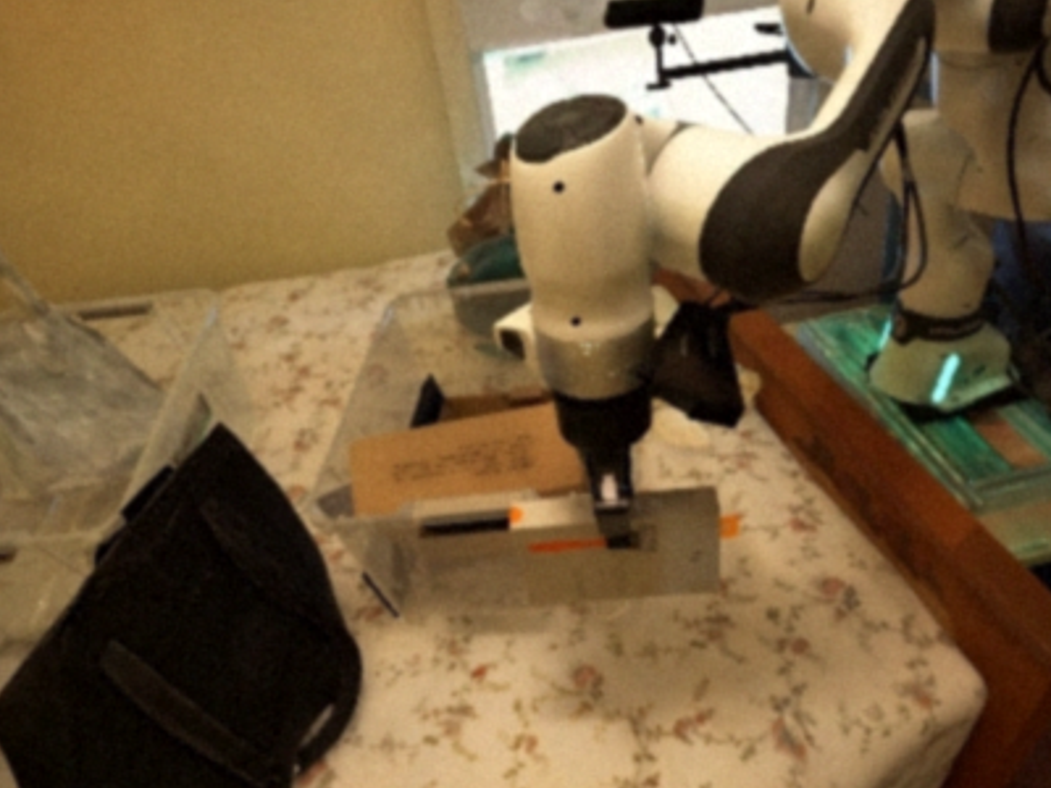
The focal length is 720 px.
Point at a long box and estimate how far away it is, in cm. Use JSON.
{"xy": [566, 526], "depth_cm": 63.7}
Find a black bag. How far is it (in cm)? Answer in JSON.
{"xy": [106, 739], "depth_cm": 67.7}
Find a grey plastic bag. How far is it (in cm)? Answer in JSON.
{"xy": [80, 437], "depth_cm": 111.6}
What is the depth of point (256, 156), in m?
1.766
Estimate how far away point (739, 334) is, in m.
1.267
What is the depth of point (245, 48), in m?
1.625
